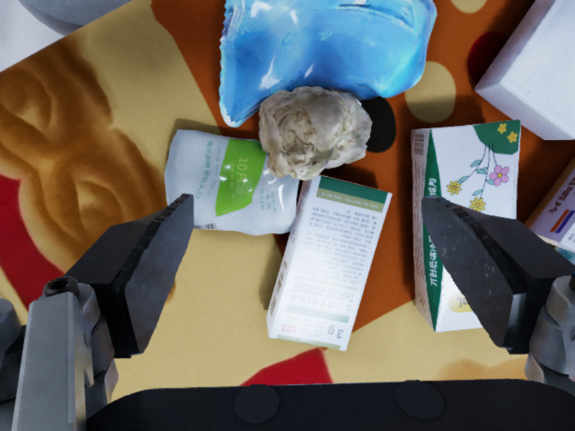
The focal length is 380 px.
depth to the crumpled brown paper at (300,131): 0.194 meters
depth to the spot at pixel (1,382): 0.066 meters
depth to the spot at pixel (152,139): 0.247 meters
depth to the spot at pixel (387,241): 0.260 meters
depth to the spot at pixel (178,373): 0.285 meters
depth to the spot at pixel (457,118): 0.241 meters
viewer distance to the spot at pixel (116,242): 0.090 meters
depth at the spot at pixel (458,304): 0.226 meters
